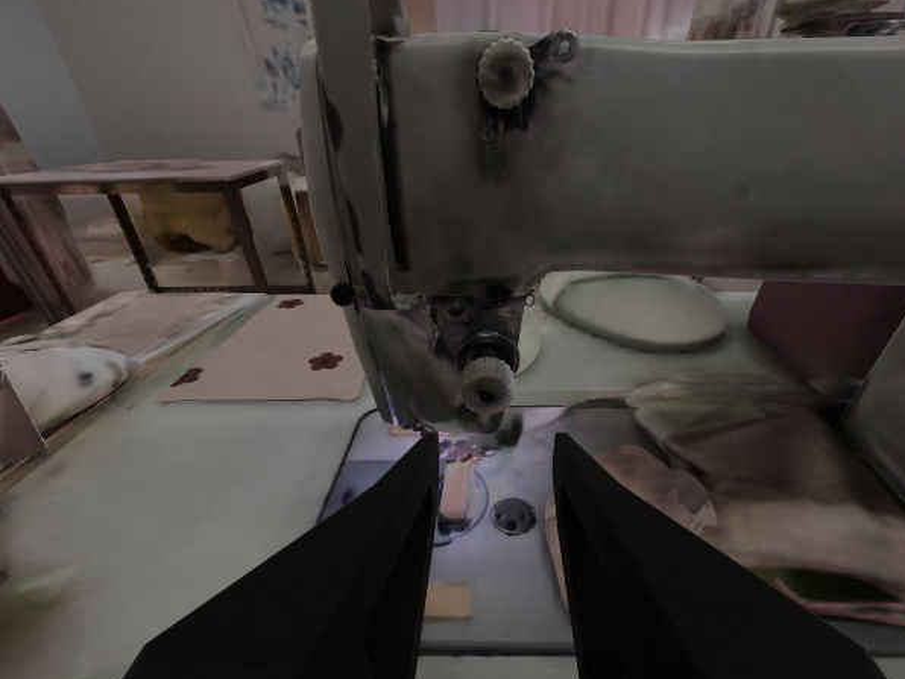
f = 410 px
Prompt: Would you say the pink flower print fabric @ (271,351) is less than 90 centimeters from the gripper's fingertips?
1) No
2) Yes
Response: 2

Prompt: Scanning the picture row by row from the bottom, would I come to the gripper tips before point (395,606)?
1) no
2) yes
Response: 1

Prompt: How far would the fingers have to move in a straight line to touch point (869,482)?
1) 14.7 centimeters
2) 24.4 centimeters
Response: 2

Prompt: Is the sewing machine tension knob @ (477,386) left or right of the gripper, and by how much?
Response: left by 0.6 centimeters

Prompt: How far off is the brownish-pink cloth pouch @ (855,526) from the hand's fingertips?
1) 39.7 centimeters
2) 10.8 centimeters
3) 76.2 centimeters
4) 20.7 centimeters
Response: 4

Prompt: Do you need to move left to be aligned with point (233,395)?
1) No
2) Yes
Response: 2

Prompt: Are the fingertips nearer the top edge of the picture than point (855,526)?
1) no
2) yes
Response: 2

